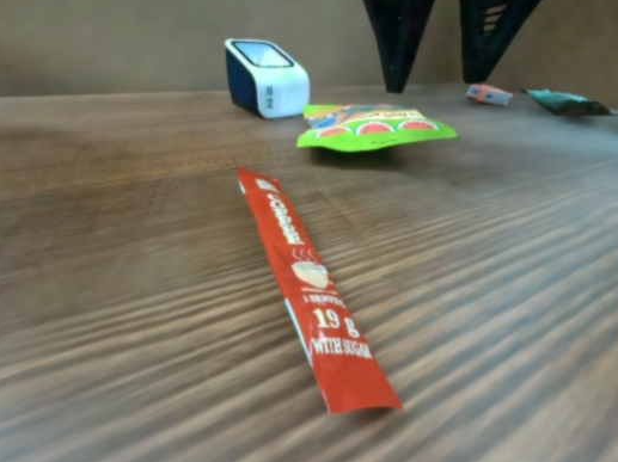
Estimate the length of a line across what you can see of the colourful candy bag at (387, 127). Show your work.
Physical span ≈ 14.6 cm
Edges: (311, 127), (449, 127)
Span in the image = 449 − 311 = 138 px
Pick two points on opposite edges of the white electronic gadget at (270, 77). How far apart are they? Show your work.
Physical span ≈ 11.9 cm
Edges: (227, 80), (307, 76)
Span in the image = √((307 − 227)² + (80 − 76)²) = 80 px
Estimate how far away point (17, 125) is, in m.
0.309
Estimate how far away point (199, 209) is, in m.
0.180
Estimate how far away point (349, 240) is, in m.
0.159
